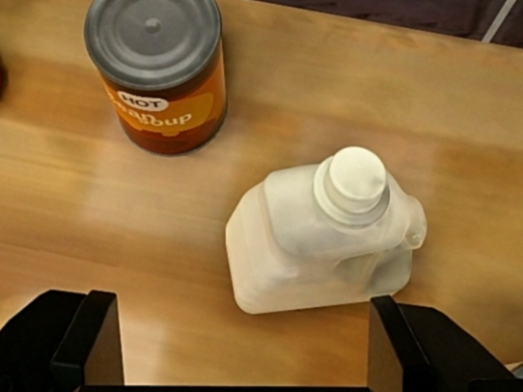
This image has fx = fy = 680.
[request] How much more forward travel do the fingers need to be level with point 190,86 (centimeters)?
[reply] 10.1
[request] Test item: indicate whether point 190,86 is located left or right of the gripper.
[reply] left
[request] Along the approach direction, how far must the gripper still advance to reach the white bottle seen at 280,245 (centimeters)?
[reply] 5.6
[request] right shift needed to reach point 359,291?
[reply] yes
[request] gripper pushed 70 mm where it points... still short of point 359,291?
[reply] yes
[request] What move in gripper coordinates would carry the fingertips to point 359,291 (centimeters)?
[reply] right 3.7 / down 3.1 / forward 8.7
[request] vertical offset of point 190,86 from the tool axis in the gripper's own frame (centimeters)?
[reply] up 3.4
